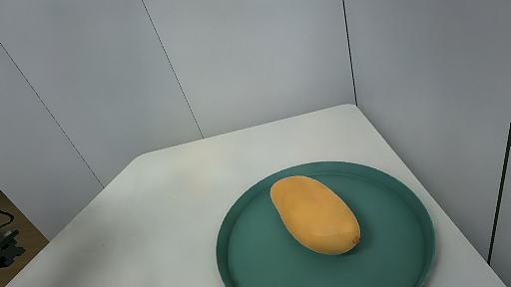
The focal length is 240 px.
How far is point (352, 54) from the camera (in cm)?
51.1
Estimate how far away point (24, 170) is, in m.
0.808
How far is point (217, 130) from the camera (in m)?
0.655
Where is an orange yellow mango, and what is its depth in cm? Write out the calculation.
Pixel: (316, 203)
Opposite edges: (279, 180), (349, 249)
Span in the image = √((349 − 279)² + (249 − 180)²) = 98 px
Actual span ≈ 10.5 cm
Depth = focal length × actual span / span in the image = 240 × 10.5 / 98 = 25.7 cm
